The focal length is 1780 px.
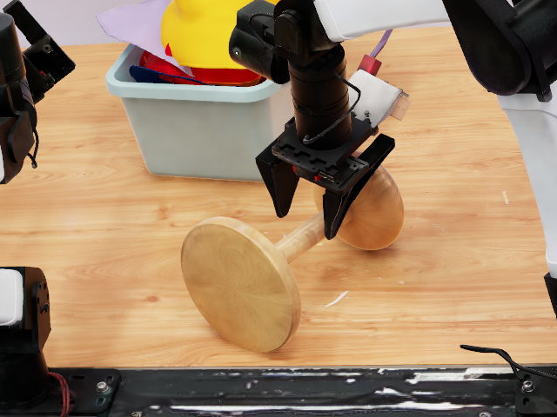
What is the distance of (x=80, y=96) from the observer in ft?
7.741

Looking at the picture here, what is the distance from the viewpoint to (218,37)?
2013mm

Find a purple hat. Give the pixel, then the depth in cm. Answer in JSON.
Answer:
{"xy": [129, 27], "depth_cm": 210.1}

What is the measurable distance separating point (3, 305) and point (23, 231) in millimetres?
392

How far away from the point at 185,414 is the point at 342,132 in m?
0.327

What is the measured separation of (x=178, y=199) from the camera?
2.119 meters

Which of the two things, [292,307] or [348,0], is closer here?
[348,0]

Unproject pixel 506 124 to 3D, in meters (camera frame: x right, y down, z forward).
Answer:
(0.276, -0.101, 2.151)

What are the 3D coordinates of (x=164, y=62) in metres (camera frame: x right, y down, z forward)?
(-0.132, -0.168, 2.055)

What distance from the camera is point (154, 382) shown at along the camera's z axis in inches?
72.33

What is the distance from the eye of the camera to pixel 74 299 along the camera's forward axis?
1.982m

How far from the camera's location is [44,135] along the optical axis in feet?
7.508

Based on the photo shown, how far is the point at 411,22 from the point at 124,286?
53.4 cm

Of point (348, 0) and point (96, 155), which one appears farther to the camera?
point (96, 155)

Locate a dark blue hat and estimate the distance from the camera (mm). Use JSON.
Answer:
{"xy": [141, 72], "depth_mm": 2074}

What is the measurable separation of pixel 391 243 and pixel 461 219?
10.0cm

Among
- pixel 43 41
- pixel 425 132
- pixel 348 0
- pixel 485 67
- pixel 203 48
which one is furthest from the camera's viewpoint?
pixel 425 132

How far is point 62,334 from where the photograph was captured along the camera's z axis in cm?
193.2

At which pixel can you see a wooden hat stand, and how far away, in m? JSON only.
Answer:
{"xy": [239, 304], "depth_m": 1.831}

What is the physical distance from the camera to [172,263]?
2.011m
